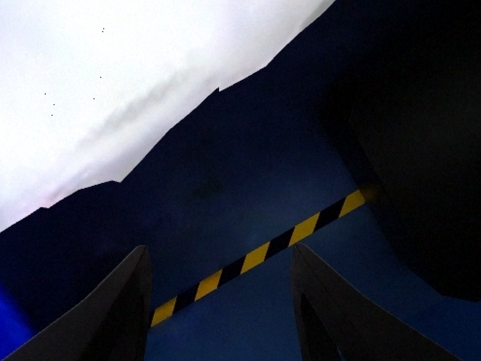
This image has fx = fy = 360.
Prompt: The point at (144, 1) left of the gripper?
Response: Yes

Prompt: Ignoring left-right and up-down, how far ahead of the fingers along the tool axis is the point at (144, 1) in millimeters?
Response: Roughly 148 mm

